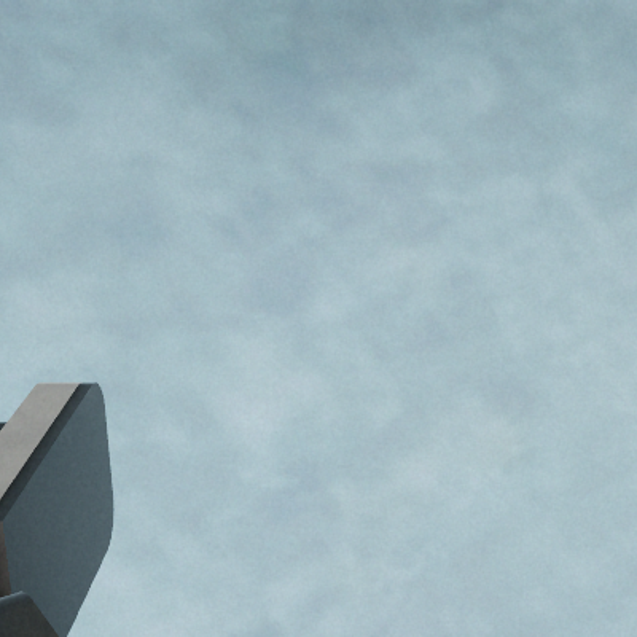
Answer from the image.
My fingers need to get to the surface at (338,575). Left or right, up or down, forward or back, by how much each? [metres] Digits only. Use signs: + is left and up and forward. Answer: (0.016, -0.074, 0.091)
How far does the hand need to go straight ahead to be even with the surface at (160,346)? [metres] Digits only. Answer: 0.091
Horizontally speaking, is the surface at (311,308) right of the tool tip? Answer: Nope.
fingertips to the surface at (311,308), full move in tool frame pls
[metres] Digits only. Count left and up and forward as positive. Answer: (0.020, -0.013, 0.091)
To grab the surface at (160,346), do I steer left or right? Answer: left
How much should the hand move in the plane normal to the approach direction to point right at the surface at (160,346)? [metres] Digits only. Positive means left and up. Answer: (0.051, -0.021)
